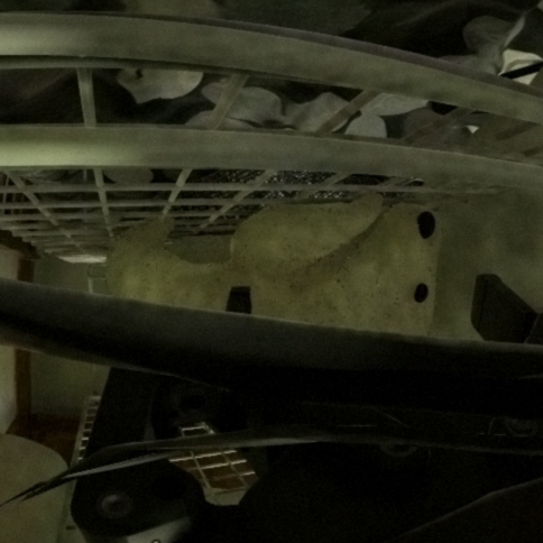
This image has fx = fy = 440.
**Can you estimate how far point <407, 479> is from the white wire shelf rack at <342, 153>? (Unit: inches) Format: JSON**
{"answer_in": 2.2}

**Work out which of point <414, 118> and point <407, 479> is closer to the camera. Format: JSON**
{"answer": "point <407, 479>"}

**the white wire shelf rack at <342, 153> further than 6 inches from cam
Format: JSON**
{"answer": false}

